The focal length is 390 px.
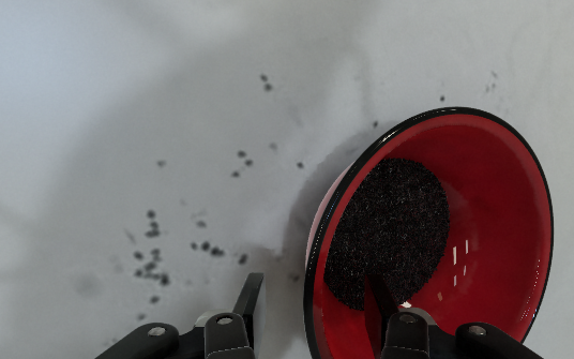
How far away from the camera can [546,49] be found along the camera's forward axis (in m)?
0.28

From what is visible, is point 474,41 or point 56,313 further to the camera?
point 474,41

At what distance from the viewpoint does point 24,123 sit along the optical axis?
16.2 cm

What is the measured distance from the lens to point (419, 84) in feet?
0.78

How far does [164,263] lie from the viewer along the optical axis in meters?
0.19

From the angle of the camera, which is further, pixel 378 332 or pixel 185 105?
pixel 185 105

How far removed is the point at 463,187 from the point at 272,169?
12.0cm

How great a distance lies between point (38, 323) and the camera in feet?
0.58

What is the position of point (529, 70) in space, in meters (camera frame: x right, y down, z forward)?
(0.179, -0.081, 0.274)

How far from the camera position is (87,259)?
18.0cm

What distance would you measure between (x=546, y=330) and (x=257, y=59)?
0.33 m

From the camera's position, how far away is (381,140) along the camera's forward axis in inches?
6.28

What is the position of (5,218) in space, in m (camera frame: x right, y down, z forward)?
(-0.112, 0.015, 0.165)

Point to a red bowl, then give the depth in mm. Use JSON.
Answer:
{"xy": [511, 209], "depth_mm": 223}

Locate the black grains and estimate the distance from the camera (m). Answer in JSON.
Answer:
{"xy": [409, 234], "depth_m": 0.237}

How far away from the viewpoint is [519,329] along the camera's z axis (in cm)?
21.7

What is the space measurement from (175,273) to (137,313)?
0.02 meters

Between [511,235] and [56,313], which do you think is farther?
[511,235]

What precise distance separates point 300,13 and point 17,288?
0.587 ft
